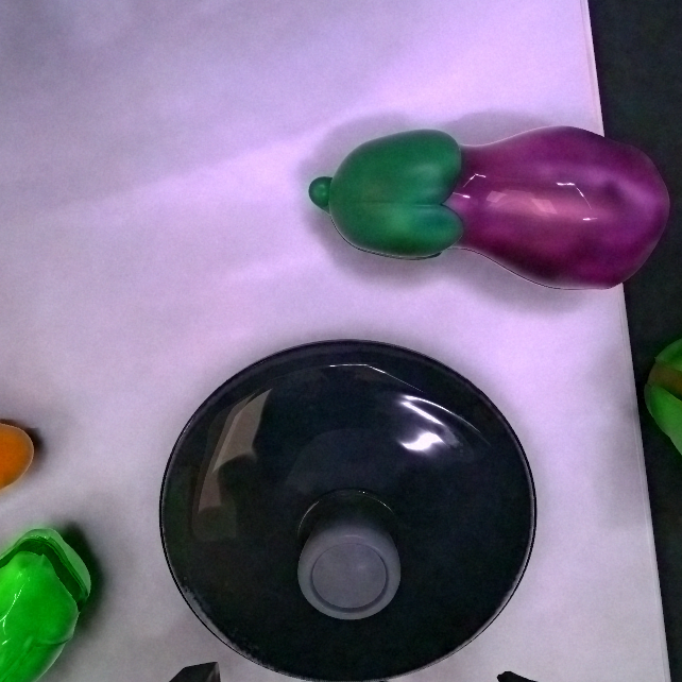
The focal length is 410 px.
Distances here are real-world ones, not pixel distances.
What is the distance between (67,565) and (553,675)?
16.3cm

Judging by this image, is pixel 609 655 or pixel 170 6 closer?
pixel 170 6

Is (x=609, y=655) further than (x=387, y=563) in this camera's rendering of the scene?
Yes

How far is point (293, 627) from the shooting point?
5.25 inches

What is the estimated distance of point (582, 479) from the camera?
0.131 meters

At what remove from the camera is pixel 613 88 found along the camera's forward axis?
4.31 inches

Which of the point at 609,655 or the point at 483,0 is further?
the point at 609,655

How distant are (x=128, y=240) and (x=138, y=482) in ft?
0.247

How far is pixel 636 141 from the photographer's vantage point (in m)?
0.112

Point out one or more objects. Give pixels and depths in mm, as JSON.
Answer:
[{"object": "purple eggplant", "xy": [592, 227], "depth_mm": 80}, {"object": "black round disc", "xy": [308, 493], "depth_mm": 123}]

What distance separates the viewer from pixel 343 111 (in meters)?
0.110

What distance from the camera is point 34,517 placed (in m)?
0.142

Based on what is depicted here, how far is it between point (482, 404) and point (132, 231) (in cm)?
11.3

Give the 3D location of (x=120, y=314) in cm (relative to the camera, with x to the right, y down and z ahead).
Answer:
(-6.4, -0.9, 12.6)

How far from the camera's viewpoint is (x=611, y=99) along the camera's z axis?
0.361ft

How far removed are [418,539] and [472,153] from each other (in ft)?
0.350

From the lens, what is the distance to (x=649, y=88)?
10.9cm

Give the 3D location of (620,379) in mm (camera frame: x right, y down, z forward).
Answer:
(87, 11, 123)
